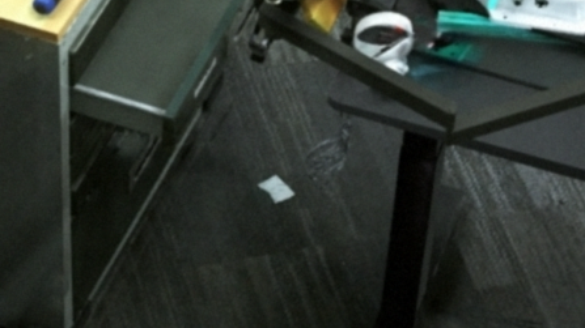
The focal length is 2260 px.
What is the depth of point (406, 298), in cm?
405.3
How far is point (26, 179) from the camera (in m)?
3.603
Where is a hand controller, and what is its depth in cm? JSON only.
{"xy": [398, 49], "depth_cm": 342.0}
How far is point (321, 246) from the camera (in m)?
4.267
